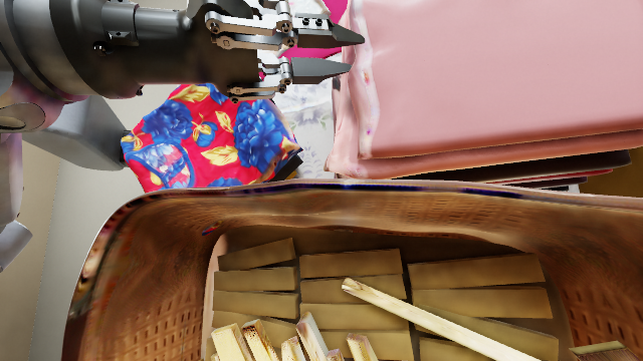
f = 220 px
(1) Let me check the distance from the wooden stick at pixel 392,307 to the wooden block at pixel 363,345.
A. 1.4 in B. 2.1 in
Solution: B
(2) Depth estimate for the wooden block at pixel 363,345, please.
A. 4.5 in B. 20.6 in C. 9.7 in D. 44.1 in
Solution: C
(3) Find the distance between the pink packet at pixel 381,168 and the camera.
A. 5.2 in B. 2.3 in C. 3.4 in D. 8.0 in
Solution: D
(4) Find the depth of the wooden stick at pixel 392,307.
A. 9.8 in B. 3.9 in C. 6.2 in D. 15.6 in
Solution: A
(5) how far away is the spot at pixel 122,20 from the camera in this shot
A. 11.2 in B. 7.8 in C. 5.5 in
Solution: C
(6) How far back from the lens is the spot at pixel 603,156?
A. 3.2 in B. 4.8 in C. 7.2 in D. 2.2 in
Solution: C
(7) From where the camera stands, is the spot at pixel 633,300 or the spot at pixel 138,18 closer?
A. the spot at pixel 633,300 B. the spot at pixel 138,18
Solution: B
